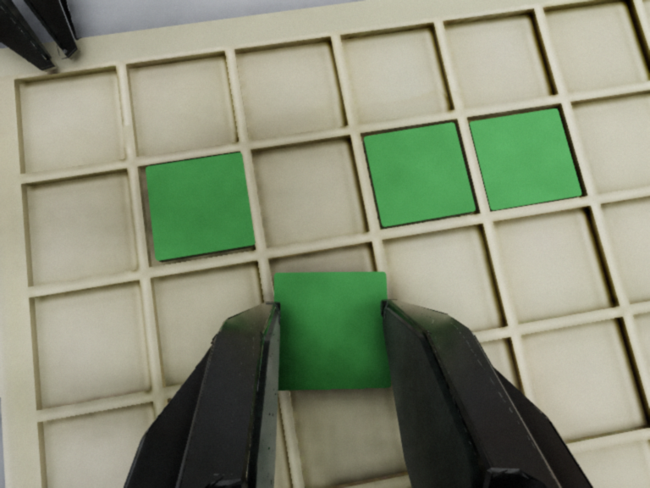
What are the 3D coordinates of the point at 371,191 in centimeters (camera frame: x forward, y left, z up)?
(12.1, -1.2, 1.4)

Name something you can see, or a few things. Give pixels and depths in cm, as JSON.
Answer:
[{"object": "green tile", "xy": [532, 175], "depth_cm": 12.2}]

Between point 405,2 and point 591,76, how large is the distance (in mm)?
56

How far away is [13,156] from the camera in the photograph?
119 mm

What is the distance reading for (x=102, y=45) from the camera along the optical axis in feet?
0.41

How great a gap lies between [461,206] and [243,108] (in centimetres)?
6.2

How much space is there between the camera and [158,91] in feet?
0.41

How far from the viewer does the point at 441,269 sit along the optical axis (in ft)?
0.39

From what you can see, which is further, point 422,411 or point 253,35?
point 253,35

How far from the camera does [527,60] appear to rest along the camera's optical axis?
0.432 feet

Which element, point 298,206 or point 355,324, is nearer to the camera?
point 355,324

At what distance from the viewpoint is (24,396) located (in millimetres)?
109

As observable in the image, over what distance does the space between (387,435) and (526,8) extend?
0.12 m

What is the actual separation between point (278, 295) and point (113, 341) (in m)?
0.04

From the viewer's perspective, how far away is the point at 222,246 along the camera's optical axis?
0.382ft

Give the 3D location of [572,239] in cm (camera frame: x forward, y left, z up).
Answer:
(12.3, -6.4, 0.1)

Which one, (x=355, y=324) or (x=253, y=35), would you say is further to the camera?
(x=253, y=35)

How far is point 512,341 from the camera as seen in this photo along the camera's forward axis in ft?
0.38
